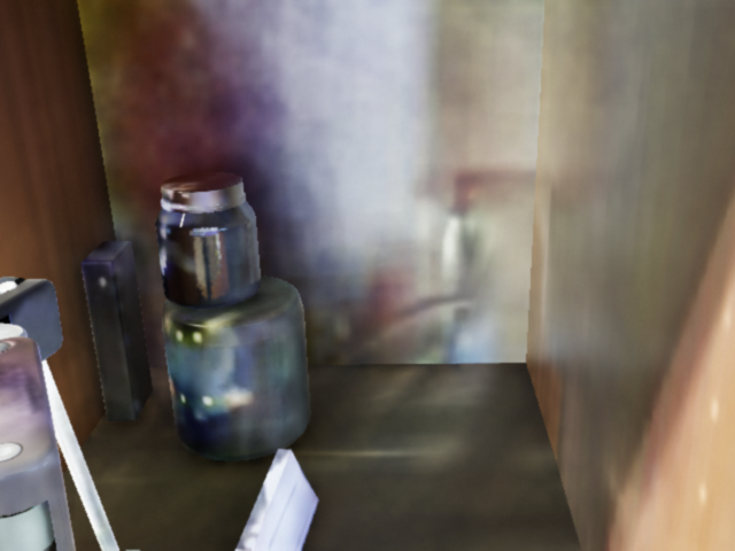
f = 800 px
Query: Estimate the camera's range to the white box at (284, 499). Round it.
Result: 46 cm
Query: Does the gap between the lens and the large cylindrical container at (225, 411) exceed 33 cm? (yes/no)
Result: yes
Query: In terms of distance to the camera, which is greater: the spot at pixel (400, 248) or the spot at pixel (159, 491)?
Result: the spot at pixel (400, 248)
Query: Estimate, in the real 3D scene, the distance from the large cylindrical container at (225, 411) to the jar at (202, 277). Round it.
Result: 9 cm
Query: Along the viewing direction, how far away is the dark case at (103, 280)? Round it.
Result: 55 cm
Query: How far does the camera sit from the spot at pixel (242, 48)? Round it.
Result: 58 cm
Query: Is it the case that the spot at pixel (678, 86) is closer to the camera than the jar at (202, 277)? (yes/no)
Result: yes
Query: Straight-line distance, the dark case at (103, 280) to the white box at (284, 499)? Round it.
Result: 21 cm
